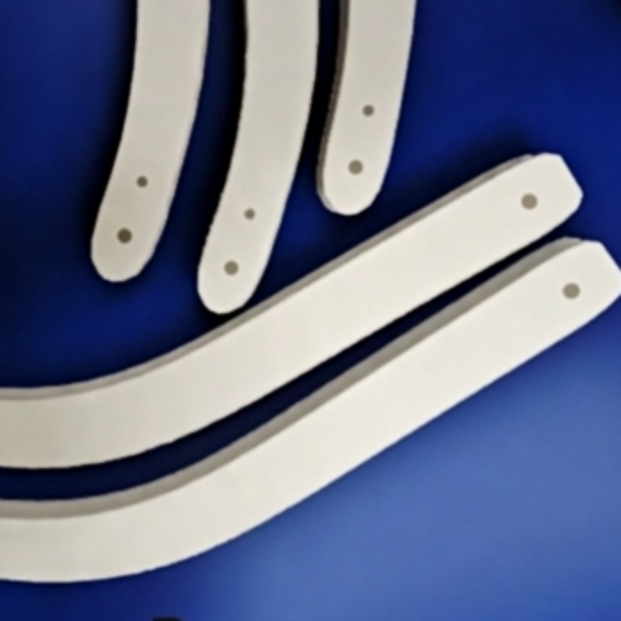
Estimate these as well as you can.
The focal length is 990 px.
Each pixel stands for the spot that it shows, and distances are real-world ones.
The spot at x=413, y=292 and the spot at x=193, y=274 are 3.6 centimeters apart.
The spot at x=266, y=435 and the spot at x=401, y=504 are 2.6 centimeters apart.
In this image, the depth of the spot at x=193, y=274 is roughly 16.2 centimeters.
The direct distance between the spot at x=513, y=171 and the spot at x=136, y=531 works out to 8.1 centimeters.
